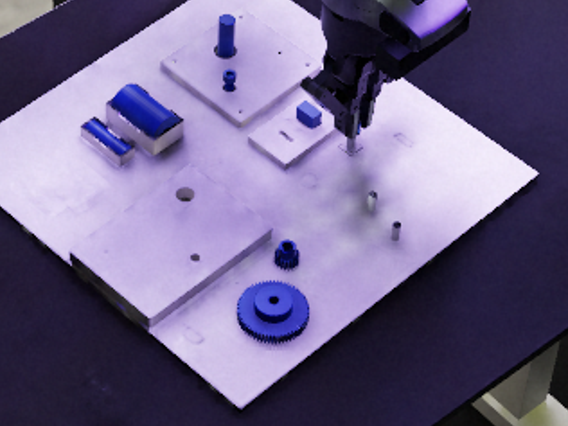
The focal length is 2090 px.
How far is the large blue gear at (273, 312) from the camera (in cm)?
179.6
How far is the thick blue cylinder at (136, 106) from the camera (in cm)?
202.3
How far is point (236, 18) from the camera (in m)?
2.036
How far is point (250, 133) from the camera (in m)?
1.931
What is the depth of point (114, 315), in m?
1.804
